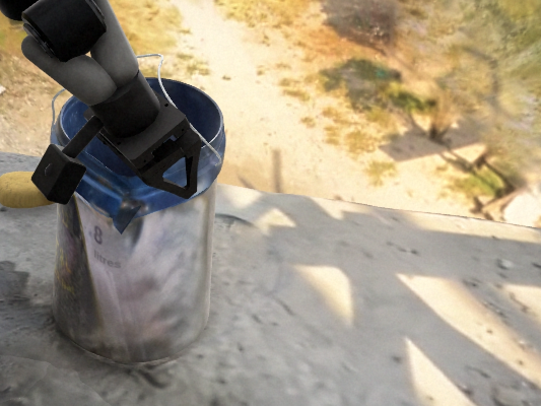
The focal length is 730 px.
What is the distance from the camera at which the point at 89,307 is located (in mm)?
830

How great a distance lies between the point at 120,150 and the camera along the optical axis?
662mm

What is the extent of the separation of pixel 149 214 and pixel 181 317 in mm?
162

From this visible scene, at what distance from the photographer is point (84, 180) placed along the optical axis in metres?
0.741

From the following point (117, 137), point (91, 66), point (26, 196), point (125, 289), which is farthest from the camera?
point (26, 196)

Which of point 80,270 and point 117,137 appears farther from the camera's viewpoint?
point 80,270

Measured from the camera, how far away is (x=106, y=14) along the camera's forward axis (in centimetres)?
62.9

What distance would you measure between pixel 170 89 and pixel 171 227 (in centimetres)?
21.1

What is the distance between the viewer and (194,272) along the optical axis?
0.847 m

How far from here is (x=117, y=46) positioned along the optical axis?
63.1 centimetres

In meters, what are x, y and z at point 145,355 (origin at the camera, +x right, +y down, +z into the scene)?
(-0.148, 0.181, 0.864)

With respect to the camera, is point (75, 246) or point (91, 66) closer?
point (91, 66)

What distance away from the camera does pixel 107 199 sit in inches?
28.79

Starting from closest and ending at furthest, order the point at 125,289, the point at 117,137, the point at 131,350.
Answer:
the point at 117,137 < the point at 125,289 < the point at 131,350

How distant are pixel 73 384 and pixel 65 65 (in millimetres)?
390

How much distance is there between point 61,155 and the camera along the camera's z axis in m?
0.654

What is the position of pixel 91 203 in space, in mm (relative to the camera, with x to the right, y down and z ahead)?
(-181, 1, 740)

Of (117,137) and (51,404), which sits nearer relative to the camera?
(117,137)

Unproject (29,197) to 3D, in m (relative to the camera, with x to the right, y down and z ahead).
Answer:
(-0.348, -0.008, 1.055)

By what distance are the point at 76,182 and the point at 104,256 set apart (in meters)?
0.135

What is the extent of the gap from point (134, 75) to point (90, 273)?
257mm

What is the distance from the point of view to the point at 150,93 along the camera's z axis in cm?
66.5

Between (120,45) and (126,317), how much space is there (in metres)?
0.328
